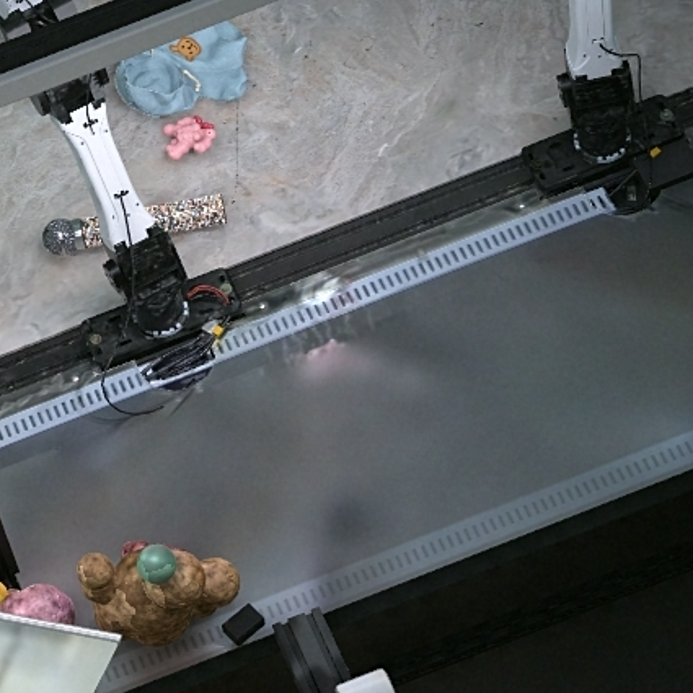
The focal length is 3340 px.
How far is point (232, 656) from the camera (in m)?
4.020
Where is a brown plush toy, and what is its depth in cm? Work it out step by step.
Pixel: (163, 605)
Endpoints: (93, 604), (239, 584)
Apparent span = sqrt((239 - 93)^2 + (604 - 584)^2) = 147 px
Actual span: about 17.4 cm
Distance = focal length * actual span / apparent span = 3340 * 17.4 / 147 = 395.3 cm
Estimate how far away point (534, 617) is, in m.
4.599
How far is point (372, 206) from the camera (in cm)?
427.8
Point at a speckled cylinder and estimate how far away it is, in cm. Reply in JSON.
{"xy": [178, 211], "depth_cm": 427.8}
